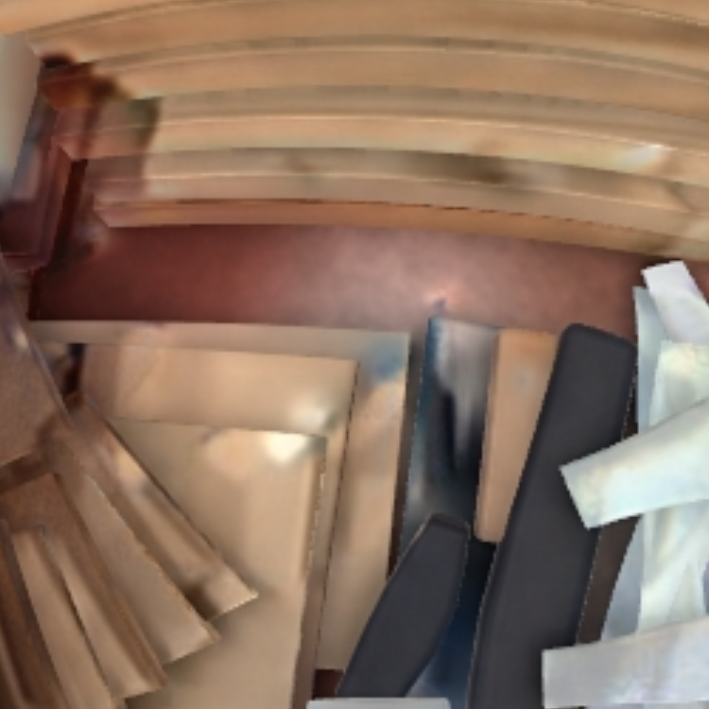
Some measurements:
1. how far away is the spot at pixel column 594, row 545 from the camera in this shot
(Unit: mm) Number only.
153
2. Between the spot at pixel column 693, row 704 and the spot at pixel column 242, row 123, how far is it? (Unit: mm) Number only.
196
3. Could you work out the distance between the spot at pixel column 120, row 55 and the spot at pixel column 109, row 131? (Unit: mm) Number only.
23
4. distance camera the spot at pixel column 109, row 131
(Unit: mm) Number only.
170
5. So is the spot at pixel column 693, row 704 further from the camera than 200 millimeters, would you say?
No.
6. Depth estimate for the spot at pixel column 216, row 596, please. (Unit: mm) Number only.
163
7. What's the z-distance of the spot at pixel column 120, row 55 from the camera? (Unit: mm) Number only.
155
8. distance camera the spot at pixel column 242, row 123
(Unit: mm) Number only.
166
